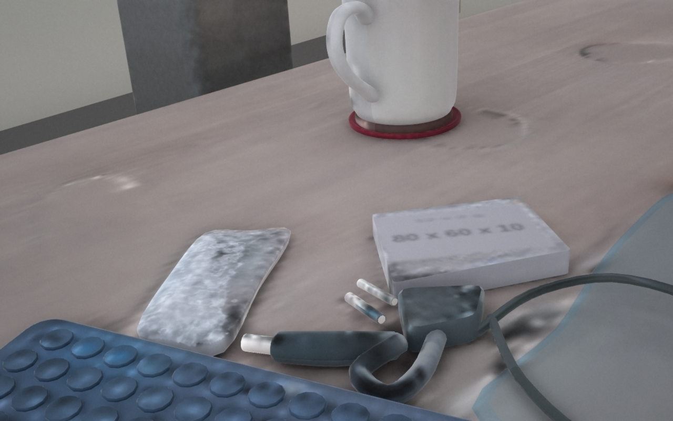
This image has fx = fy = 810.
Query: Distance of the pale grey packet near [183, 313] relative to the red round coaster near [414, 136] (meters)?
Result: about 0.273 meters
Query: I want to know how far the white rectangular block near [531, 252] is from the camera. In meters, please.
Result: about 0.400 meters
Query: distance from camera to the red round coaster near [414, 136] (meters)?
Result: about 0.594 meters
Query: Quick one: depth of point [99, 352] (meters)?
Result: about 0.344 meters
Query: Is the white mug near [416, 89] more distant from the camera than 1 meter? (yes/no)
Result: no
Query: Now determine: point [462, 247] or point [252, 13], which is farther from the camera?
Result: point [252, 13]
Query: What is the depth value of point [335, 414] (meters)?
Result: about 0.297 meters
